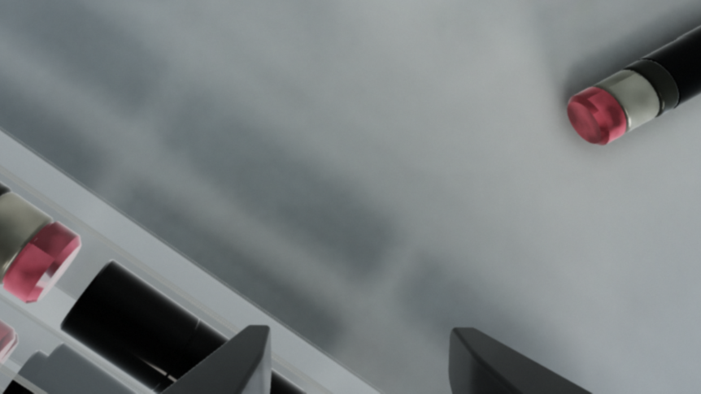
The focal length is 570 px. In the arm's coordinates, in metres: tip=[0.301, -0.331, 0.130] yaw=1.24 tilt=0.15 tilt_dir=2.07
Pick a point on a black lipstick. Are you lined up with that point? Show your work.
Black lipstick: pixel (117, 300)
Going straight down, the gripper lands at: (313, 246)
Offset right in the image ≈ -0.048 m
Offset up in the image ≈ 0.004 m
Image right, in the arm's axes = (cos(yaw), sin(yaw)) = (cos(1.24), sin(1.24)) = (0.325, 0.946)
Image up, in the arm's axes = (-sin(yaw), cos(yaw)) = (-0.946, 0.325)
Move = offset right × image right + offset up × image up = -0.048 × (0.325, 0.946) + 0.004 × (-0.946, 0.325) = (-0.019, -0.044) m
New position = tip + move = (0.301, -0.331) + (-0.019, -0.044) = (0.282, -0.375) m
Length of the move = √((-0.019)² + (-0.044)²) = 0.048 m
Lined up (within 0.02 m)? 0.048 ≥ 0.02, so no
